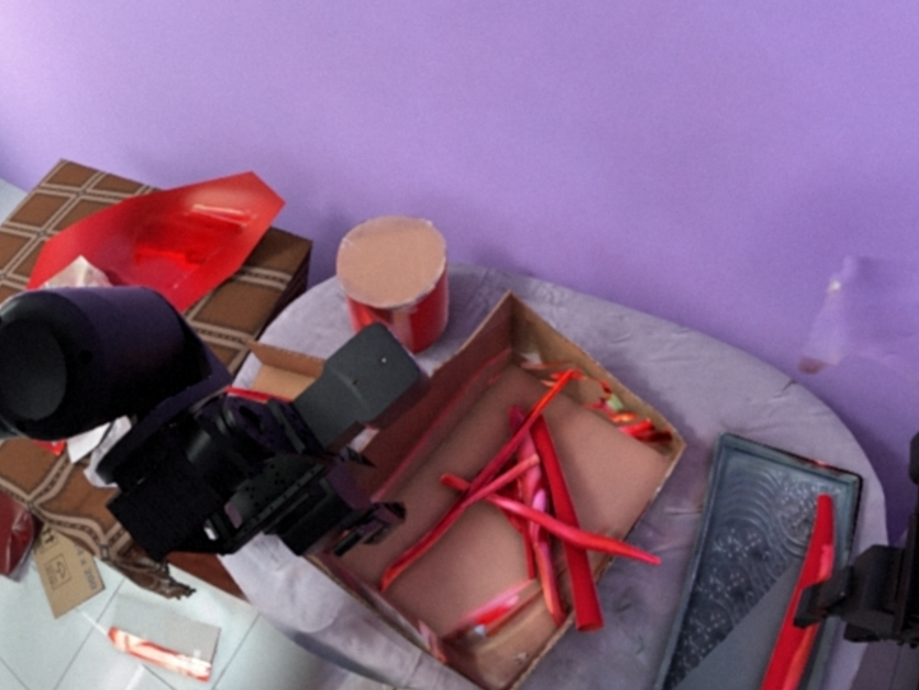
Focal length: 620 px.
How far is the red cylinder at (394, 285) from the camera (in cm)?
73.2
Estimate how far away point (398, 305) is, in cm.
68.8
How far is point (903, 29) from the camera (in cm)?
38.7
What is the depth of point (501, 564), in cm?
59.4
